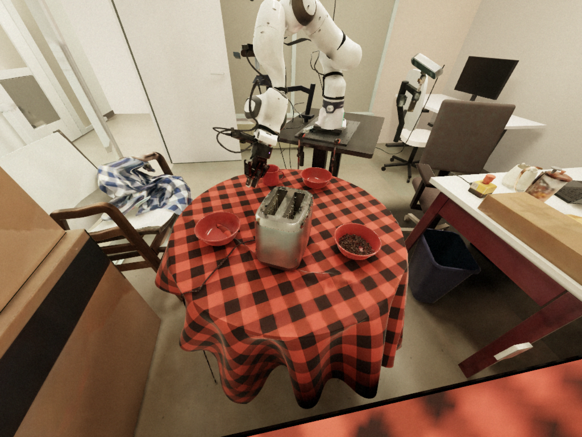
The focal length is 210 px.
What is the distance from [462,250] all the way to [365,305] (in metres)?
1.06

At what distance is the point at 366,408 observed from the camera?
38.50 inches

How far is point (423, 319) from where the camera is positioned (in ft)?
4.39

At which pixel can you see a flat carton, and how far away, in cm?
(560,242), 72.3 cm

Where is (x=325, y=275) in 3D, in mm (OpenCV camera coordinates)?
(109, 176, 662)

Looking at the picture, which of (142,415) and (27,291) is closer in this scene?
(27,291)

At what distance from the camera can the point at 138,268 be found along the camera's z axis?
3.725ft

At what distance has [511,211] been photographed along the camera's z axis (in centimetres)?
85.6

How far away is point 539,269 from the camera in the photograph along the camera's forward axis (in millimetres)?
779

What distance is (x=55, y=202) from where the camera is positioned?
1.01 metres

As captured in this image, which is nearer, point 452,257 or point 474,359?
point 474,359

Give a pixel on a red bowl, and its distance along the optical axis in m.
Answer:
(204, 233), 0.795 m

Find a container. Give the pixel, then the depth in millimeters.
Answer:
(537, 188), 949 millimeters

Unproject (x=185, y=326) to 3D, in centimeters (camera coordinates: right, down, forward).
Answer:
(-32.5, 33.0, 65.3)

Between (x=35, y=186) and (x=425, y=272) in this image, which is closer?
(x=35, y=186)

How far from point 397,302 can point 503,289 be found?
4.635 ft

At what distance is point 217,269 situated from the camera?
2.256ft

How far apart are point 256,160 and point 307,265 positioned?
422 mm

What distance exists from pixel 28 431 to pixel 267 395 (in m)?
0.80

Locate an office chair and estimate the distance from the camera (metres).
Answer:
(462, 123), 1.494 metres

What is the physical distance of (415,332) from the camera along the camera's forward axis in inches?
50.36

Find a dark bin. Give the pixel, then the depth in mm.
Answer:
(431, 266), 1217 mm

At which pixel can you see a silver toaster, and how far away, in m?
[273, 222], 0.591 m
